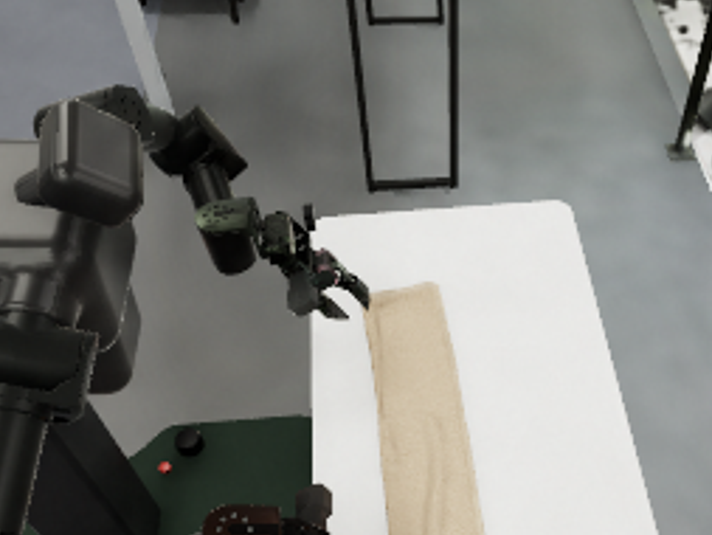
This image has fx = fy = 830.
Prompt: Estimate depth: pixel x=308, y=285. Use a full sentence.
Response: From the lens, pixel x=308, y=285 is about 1.49 m away.

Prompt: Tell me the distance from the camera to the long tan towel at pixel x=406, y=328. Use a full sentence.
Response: The estimated depth of the long tan towel at pixel x=406, y=328 from the camera is 1.70 m.

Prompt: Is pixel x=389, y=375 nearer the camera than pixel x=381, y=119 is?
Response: yes

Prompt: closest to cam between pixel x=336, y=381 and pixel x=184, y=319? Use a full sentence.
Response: Measured from the camera, the closer of pixel x=336, y=381 and pixel x=184, y=319 is pixel x=336, y=381.

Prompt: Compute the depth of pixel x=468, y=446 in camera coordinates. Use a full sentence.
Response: The depth at pixel x=468, y=446 is 1.50 m.

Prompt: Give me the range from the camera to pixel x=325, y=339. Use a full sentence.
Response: The range from the camera to pixel x=325, y=339 is 1.71 m.

